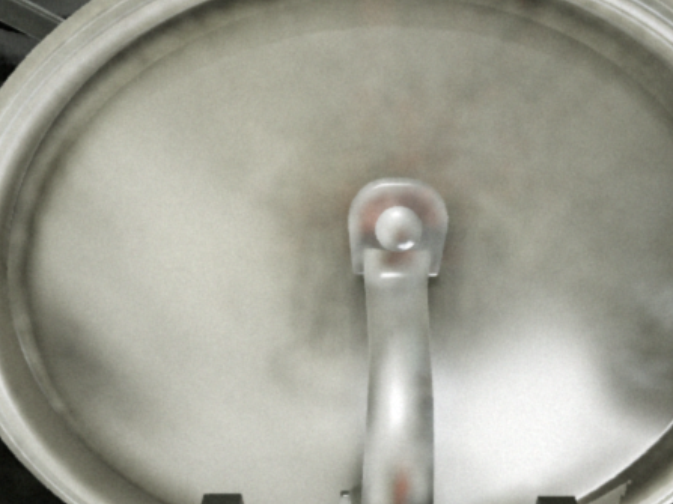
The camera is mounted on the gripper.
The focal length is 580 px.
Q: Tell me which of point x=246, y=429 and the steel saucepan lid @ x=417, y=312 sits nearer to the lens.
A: The steel saucepan lid @ x=417, y=312.
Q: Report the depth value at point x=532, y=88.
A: The depth is 10.6 centimeters.
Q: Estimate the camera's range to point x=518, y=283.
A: 11.9 centimeters, roughly.
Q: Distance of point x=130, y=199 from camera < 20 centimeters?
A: yes
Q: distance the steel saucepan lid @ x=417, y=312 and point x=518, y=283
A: My estimate is 2.7 centimeters.
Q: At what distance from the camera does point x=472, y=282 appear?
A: Depth: 11.8 centimeters.
